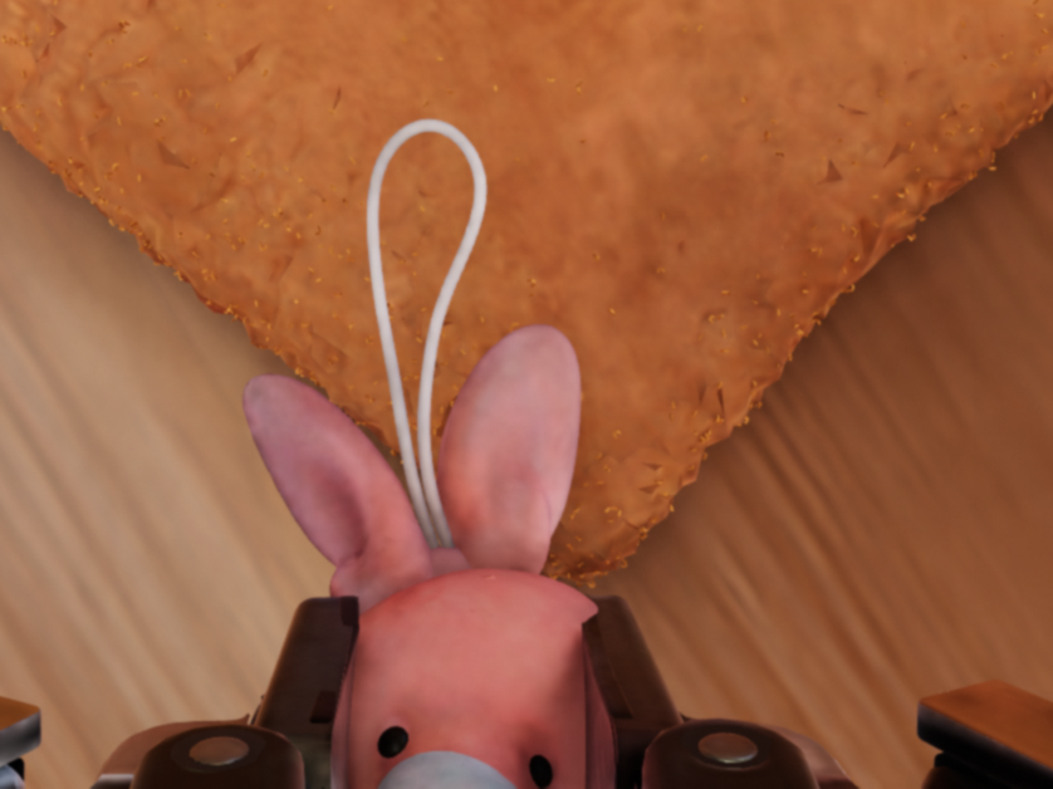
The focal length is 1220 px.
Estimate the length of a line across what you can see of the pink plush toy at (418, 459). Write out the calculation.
Actual size: about 3.4 cm
Opposite edges: (269, 471), (576, 448)
Size in the image = sqrt((576 - 269)^2 + (471 - 448)^2) = 308 px
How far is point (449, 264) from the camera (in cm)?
17.8
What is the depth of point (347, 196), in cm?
17.9
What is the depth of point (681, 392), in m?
0.18
